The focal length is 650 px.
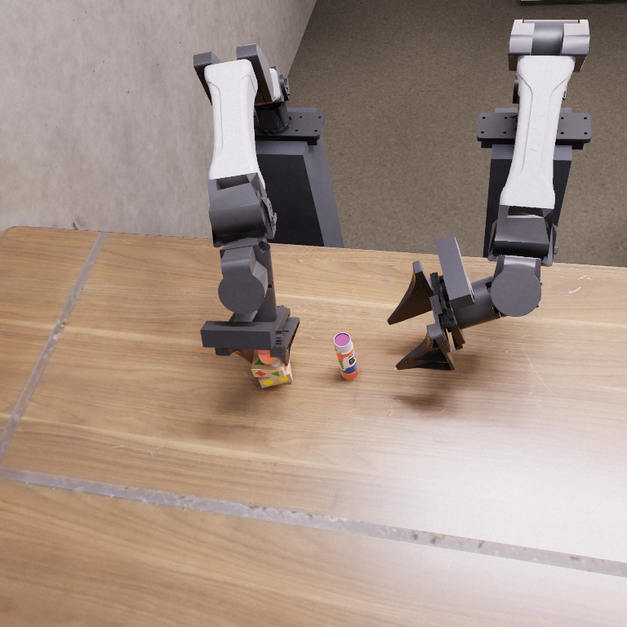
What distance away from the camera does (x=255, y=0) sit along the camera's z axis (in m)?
2.405

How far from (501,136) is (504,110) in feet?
0.312

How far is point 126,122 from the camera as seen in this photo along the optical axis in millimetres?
1678

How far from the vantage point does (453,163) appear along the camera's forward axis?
238.7 centimetres

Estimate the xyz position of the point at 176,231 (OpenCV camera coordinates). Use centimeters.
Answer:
(-42.3, -25.4, 200.0)

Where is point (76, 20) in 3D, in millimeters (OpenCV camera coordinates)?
(-532, -656, 1450)

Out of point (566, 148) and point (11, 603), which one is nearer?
point (11, 603)

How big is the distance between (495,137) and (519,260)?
0.522 meters

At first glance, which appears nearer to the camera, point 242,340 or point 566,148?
point 242,340

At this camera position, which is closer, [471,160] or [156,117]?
[156,117]

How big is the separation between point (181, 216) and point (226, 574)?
1365mm

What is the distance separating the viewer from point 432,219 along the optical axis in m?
2.258

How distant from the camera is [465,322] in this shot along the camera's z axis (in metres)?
0.842

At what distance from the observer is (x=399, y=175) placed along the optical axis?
2.400 metres

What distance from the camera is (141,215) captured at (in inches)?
70.68

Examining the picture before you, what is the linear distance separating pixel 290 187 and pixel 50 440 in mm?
688

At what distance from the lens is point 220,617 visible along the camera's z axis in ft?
2.717

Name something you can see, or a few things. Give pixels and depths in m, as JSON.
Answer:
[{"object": "glue stick", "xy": [345, 358], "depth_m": 0.932}, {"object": "cube", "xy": [264, 373], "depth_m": 0.970}]
